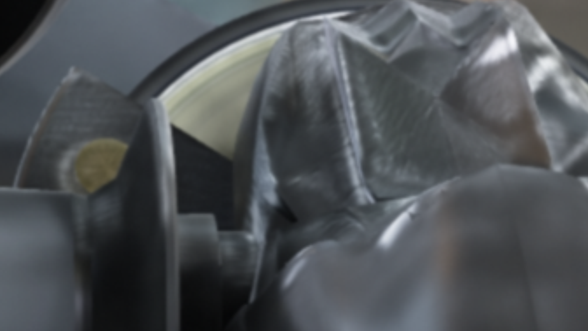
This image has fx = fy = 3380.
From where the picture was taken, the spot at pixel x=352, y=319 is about 44 centimeters away.
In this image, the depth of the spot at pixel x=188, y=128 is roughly 55 centimeters.
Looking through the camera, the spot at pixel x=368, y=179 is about 48 centimeters away.
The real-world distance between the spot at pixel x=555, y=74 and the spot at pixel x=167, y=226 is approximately 7 centimeters.
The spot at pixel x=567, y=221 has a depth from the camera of 44 centimeters.
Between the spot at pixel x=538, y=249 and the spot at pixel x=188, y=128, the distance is 12 centimeters.
